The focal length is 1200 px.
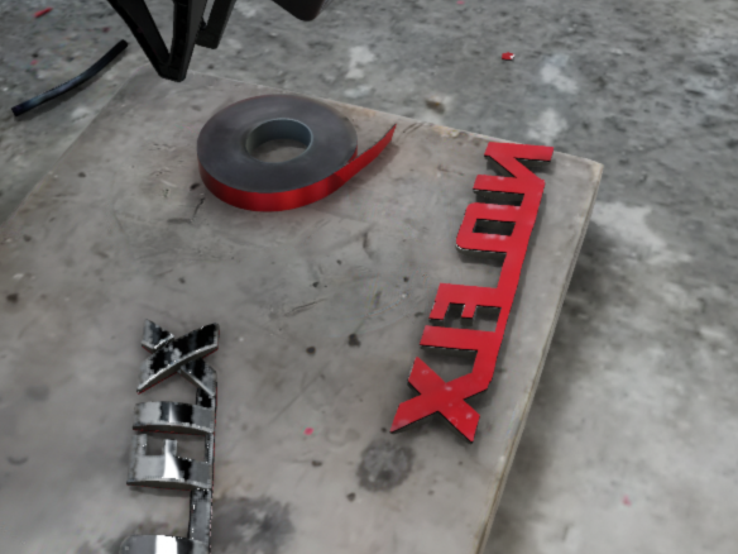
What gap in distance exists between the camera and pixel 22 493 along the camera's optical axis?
508 mm

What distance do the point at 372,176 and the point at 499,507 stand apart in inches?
8.10

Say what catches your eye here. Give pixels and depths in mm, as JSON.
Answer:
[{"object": "thin black stick", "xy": [116, 49], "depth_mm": 812}, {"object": "tape roll", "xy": [331, 127], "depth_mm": 674}, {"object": "red letter word", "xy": [434, 396], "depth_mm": 541}, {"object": "silver letter strip", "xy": [191, 550], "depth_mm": 482}]

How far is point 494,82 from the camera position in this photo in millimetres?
803

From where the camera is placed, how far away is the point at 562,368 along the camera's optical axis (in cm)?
61.7

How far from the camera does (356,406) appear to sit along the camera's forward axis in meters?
0.55

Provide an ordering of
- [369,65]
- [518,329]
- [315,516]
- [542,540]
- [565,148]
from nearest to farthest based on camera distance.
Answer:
[315,516] < [542,540] < [518,329] < [565,148] < [369,65]

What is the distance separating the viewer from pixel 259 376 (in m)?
0.56

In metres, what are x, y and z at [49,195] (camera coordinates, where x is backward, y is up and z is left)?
(-0.649, 0.044, 0.173)

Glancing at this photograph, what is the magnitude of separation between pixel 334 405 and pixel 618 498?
0.460ft

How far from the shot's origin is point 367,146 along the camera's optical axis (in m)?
0.68

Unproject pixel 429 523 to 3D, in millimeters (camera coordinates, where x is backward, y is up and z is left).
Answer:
(-500, -103, -25)

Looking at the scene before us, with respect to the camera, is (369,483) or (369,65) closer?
(369,483)

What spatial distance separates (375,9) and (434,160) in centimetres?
23.2

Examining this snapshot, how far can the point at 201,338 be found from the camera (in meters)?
0.57

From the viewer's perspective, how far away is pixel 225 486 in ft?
1.68

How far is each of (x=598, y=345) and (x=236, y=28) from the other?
37.1 centimetres

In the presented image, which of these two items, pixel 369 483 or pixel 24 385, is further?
pixel 24 385
